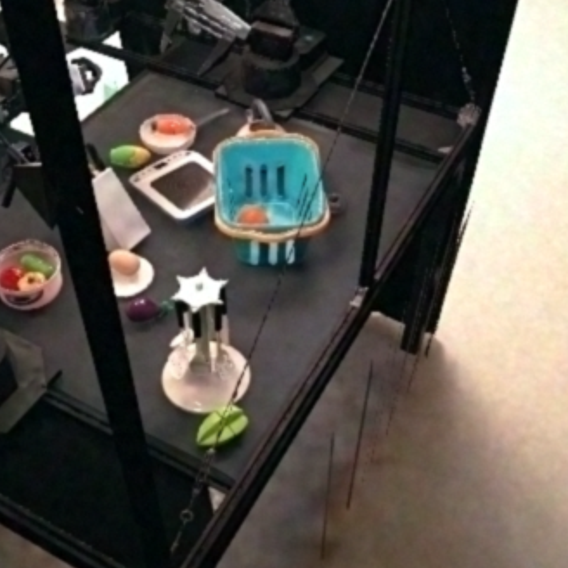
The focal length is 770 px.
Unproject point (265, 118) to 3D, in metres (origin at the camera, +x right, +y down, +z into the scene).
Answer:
(-0.035, -0.321, 1.505)

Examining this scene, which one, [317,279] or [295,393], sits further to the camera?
[317,279]

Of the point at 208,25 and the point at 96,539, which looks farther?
the point at 208,25

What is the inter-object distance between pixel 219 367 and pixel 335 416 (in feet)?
3.045

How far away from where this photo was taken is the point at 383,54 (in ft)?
5.646

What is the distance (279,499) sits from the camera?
1.902m

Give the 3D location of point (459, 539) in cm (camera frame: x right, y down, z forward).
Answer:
(41.8, 60.8, 184.2)

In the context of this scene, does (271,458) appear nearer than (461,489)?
Yes

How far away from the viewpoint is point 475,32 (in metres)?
1.583

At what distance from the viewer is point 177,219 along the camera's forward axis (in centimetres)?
142.3

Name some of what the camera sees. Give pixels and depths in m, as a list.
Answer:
- white toy induction cooker (182, 186): 1.482 m
- blue basket (286, 225): 1.271 m
- shallow round container (179, 144): 1.623 m
- pink pot (18, 298): 1.259 m
- purple eggplant (137, 307): 1.260 m

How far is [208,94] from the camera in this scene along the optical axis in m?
1.759

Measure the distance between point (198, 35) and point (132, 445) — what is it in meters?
1.437

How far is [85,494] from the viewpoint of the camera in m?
1.076

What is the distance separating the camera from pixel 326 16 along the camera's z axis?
5.821ft

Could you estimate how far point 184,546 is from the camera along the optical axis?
1.028 metres

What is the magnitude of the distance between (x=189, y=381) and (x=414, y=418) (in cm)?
103.7

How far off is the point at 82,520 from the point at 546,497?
128.8 cm
